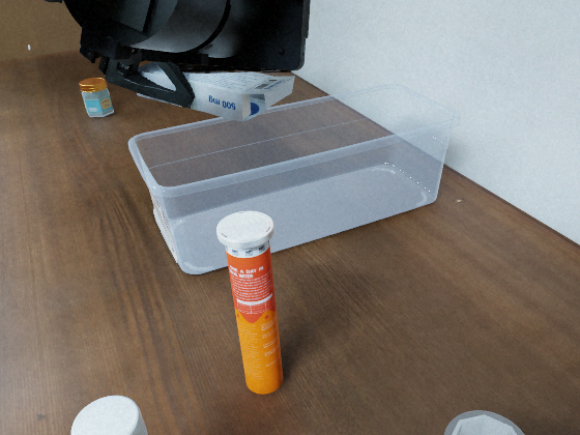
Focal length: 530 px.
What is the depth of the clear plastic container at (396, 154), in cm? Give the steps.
Physical size: about 29.8 cm
Opposite edges: (154, 207), (448, 145)
Apparent size = sqrt((448 - 154)^2 + (207 - 145)^2) = 300 px
Depth = focal length * physical size / apparent size = 530 * 29.8 / 300 = 52.6 cm
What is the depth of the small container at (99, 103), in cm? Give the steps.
Physical size: about 4.0 cm
Opposite edges: (85, 106), (110, 100)
Apparent size = sqrt((110 - 85)^2 + (106 - 100)^2) = 26 px
Depth = focal length * physical size / apparent size = 530 * 4.0 / 26 = 81.5 cm
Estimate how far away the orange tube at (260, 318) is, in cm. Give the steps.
Physical size: about 2.6 cm
Opposite edges: (237, 321), (276, 316)
Apparent size = sqrt((276 - 237)^2 + (321 - 316)^2) = 39 px
Depth = focal length * physical size / apparent size = 530 * 2.6 / 39 = 35.3 cm
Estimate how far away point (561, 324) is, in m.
0.437
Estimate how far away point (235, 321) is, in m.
0.452
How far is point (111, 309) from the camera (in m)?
0.469
